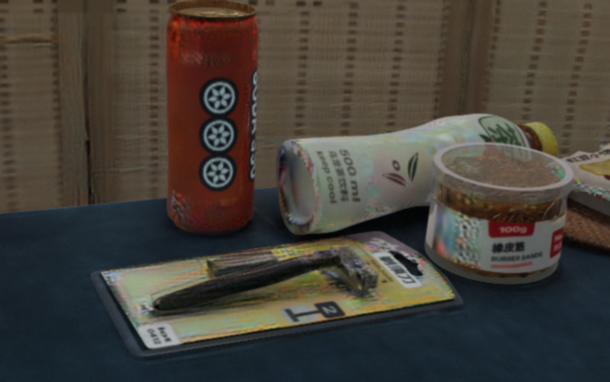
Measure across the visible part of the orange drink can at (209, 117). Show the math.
True size ≈ 5.7 cm
Edge pixels: (167, 117), (256, 117)
Apparent size = 256 - 167 = 89 px
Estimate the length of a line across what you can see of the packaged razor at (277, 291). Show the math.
True size ≈ 19.9 cm
Edge pixels: (110, 316), (438, 269)
Apparent size = √((438 - 110)² + (316 - 269)²) = 331 px
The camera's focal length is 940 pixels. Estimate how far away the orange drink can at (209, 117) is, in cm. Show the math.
Distance = focal length · true size / apparent size = 940 · 5.7 / 89 = 60.2 cm
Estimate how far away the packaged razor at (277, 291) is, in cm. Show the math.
Distance = focal length · true size / apparent size = 940 · 19.9 / 331 = 56.5 cm
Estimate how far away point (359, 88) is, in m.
1.28
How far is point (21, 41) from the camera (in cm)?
116.3
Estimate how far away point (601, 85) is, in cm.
133.1
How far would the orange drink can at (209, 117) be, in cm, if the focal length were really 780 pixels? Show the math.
Distance = focal length · true size / apparent size = 780 · 5.7 / 89 = 50.0 cm
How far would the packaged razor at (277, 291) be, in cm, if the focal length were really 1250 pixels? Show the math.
Distance = focal length · true size / apparent size = 1250 · 19.9 / 331 = 75.2 cm
